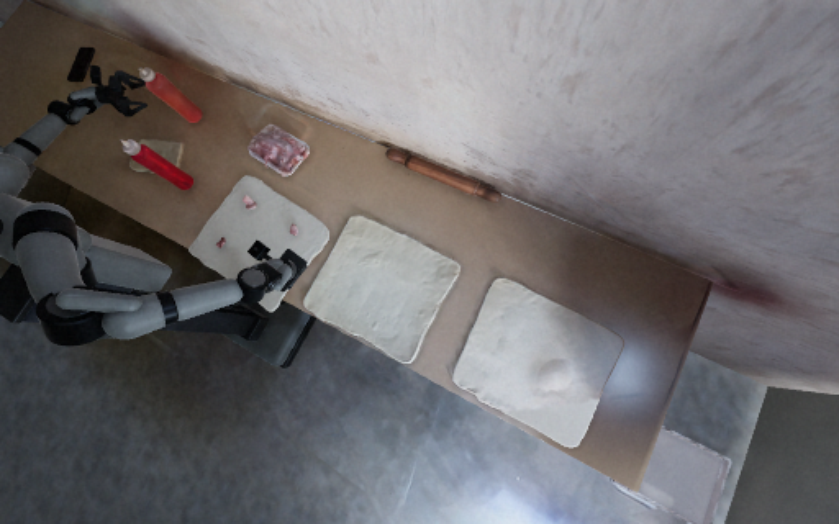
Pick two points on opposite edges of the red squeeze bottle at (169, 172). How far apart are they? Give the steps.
True size ≈ 20.1 cm
Edges: (139, 152), (191, 187)
Size in pixels = √((191 - 139)² + (187 - 152)²) = 63 px
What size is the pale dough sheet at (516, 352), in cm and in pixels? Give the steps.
True size ≈ 39.5 cm
Edges: (470, 330), (601, 394)
Size in pixels = √((601 - 470)² + (394 - 330)²) = 146 px
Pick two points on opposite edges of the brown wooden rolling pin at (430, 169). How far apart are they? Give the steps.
True size ≈ 41.0 cm
Edges: (386, 151), (501, 199)
Size in pixels = √((501 - 386)² + (199 - 151)²) = 125 px
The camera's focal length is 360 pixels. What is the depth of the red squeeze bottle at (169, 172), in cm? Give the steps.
Depth = focal length · true size / size in pixels = 360 · 20.1 / 63 = 114.9 cm
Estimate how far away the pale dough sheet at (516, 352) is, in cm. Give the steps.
Depth = focal length · true size / size in pixels = 360 · 39.5 / 146 = 97.4 cm
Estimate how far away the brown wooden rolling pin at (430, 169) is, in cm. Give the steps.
Depth = focal length · true size / size in pixels = 360 · 41.0 / 125 = 118.1 cm
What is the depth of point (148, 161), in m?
1.12
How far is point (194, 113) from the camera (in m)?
1.33
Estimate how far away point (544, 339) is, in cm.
104.4
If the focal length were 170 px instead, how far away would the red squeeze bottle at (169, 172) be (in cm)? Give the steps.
Depth = focal length · true size / size in pixels = 170 · 20.1 / 63 = 54.2 cm
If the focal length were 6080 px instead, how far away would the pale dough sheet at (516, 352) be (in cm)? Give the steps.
Depth = focal length · true size / size in pixels = 6080 · 39.5 / 146 = 1644.9 cm
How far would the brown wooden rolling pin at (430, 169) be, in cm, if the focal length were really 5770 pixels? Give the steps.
Depth = focal length · true size / size in pixels = 5770 · 41.0 / 125 = 1892.6 cm
